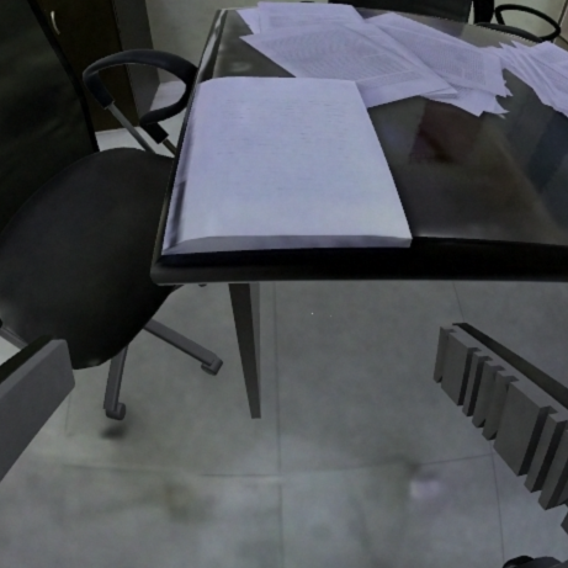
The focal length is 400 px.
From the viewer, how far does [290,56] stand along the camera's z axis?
561 mm

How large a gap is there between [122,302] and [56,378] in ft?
1.922

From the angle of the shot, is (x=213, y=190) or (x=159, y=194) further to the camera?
(x=159, y=194)

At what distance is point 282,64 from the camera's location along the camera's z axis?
542 mm

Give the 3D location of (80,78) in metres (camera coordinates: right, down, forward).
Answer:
(-0.868, -0.914, 1.419)

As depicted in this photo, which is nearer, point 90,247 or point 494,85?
point 494,85

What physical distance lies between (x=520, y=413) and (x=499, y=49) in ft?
3.122

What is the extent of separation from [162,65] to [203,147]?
1.190 feet

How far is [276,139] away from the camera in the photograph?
406mm

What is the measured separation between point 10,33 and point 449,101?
0.818 meters

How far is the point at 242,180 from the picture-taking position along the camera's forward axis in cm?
36.5

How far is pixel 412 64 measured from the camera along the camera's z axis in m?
0.563

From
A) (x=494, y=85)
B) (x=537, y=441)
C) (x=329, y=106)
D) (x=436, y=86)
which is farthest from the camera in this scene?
(x=494, y=85)

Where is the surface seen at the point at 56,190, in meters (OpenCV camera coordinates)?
(-0.494, -0.213, 0.756)

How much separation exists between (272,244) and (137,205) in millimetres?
469

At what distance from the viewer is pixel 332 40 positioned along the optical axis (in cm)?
60.7

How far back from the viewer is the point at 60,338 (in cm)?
57.7

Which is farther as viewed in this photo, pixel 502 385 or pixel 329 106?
pixel 329 106

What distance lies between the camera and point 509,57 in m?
0.677

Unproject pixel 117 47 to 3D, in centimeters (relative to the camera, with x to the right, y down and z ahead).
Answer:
(-66.3, -98.1, 133.3)

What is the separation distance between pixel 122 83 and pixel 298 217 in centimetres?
156.5

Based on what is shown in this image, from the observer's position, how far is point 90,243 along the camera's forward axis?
666 mm

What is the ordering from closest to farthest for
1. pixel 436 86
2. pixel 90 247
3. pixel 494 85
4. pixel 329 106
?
pixel 329 106, pixel 436 86, pixel 494 85, pixel 90 247
